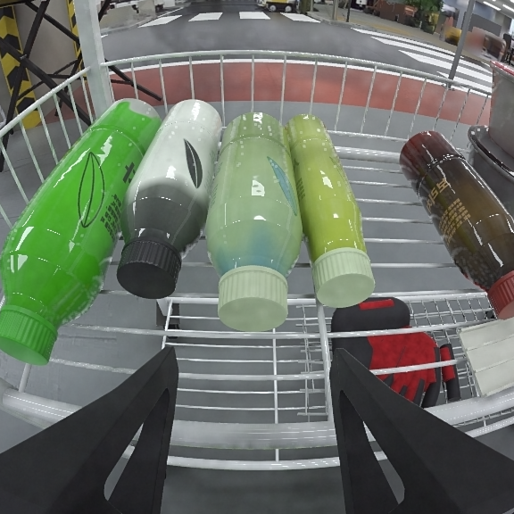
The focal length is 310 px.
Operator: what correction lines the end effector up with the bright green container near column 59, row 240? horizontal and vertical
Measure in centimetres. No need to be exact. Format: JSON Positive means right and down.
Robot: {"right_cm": -9, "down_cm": -3}
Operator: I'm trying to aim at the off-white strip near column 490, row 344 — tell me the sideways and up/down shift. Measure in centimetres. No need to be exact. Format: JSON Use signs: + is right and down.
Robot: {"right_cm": 14, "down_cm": 3}
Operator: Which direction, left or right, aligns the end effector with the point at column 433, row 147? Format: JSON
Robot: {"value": "right"}
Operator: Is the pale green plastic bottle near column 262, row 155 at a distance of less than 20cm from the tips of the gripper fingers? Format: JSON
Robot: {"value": true}
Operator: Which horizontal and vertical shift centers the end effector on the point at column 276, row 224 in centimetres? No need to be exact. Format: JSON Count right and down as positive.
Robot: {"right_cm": 1, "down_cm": -3}
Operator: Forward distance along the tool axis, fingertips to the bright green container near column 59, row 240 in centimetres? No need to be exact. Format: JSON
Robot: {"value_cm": 4}
